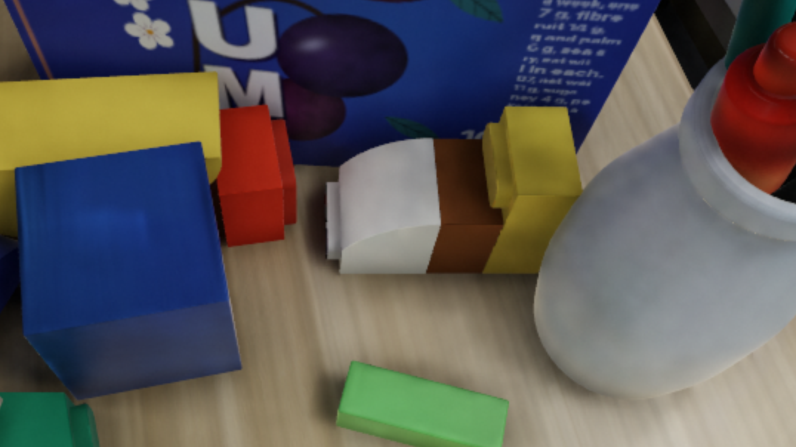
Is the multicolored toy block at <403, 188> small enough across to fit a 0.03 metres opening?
no
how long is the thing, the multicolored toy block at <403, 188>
0.083 metres
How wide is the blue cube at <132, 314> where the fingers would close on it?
0.050 metres
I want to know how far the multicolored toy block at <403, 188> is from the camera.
0.238 metres
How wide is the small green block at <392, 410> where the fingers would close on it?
0.021 metres
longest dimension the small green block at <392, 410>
0.048 metres
